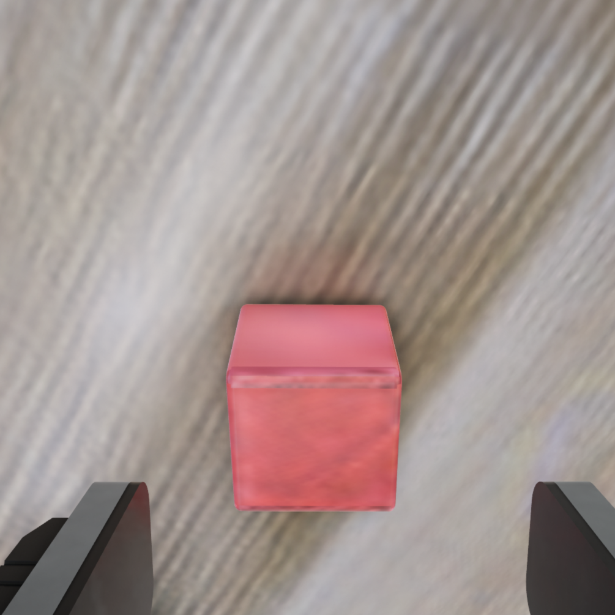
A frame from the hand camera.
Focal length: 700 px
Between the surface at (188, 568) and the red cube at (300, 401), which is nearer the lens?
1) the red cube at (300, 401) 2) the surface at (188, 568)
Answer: 1) the red cube at (300, 401)
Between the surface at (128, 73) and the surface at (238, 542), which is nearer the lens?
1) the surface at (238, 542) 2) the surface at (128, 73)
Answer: 2) the surface at (128, 73)
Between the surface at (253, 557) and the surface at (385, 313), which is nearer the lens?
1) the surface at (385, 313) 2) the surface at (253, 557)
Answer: 1) the surface at (385, 313)
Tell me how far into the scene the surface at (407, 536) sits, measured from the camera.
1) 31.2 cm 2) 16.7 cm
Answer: 2) 16.7 cm
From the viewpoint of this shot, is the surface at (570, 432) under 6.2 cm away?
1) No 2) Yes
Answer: 1) No
